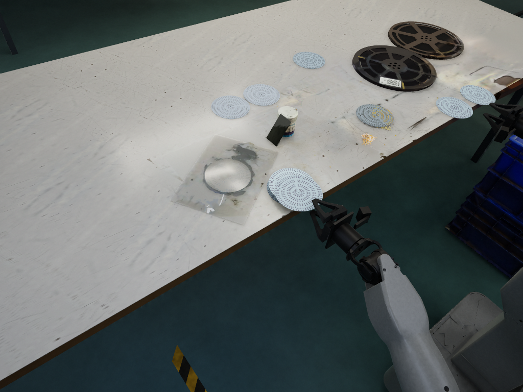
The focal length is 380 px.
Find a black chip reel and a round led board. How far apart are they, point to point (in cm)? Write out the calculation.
Black chip reel: at (408, 73), depth ≈ 147.8 cm
Round led board: at (371, 119), depth ≈ 127.5 cm
Difference across the image ≈ 29.6 cm
Depth difference = 147.8 - 127.5 = 20.3 cm
Distance = √(difference across the image² + depth difference²) = √(29.6² + 20.3²) = 35.9 cm
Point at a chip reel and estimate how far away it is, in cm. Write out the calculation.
Location: (435, 39)
Edge pixels: (391, 27), (461, 53)
Size in the image = √((461 - 391)² + (53 - 27)²) = 75 px
Physical size ≈ 32.5 cm
Distance from the camera = focal length · physical size / size in the image = 380 · 32.5 / 75 = 164.7 cm
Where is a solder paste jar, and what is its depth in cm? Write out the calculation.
Location: (288, 111)
Edge pixels: (278, 109), (297, 116)
Size in the image = √((297 - 278)² + (116 - 109)²) = 20 px
Physical size ≈ 6.3 cm
Distance from the camera = focal length · physical size / size in the image = 380 · 6.3 / 20 = 119.7 cm
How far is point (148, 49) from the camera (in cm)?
147.4
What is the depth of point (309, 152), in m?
1.147
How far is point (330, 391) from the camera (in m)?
1.456
